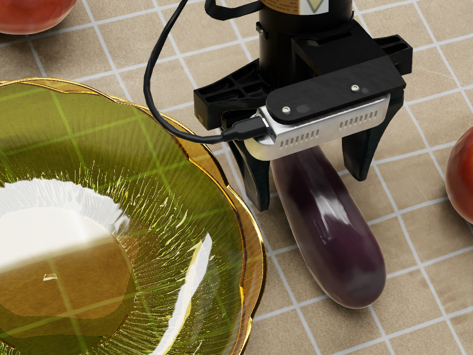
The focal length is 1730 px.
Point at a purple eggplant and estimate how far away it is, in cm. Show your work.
Location: (351, 243)
Edges: (297, 244), (361, 212)
Span in pixels = √((361 - 297)² + (244 - 212)²) = 72 px
True span ≈ 4.6 cm
Distance = focal length × true span / span in pixels = 1730 × 4.6 / 72 = 110.5 cm
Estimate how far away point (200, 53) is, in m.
1.182
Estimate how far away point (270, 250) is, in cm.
112.7
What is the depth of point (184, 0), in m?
1.027
